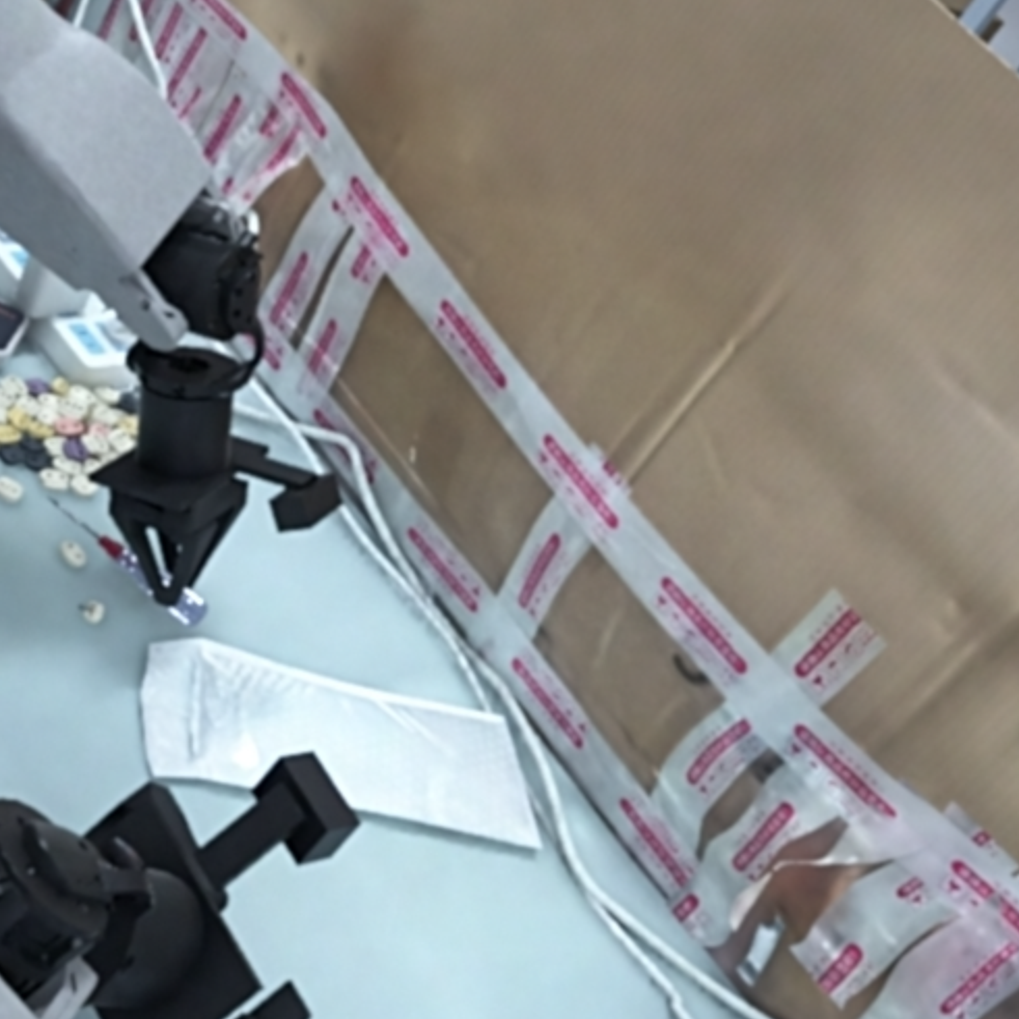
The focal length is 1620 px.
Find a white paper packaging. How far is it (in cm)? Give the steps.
Pixel: (248, 727)
Edge pixels: (141, 700), (520, 772)
Size in the image = √((520 − 141)² + (772 − 700)²) = 386 px
Actual size ≈ 26.8 cm
Distance from the camera = focal length × actual size / size in the image = 1620 × 26.8 / 386 = 112.5 cm
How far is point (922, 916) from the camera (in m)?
1.018
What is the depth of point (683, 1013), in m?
1.063
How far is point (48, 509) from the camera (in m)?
1.096
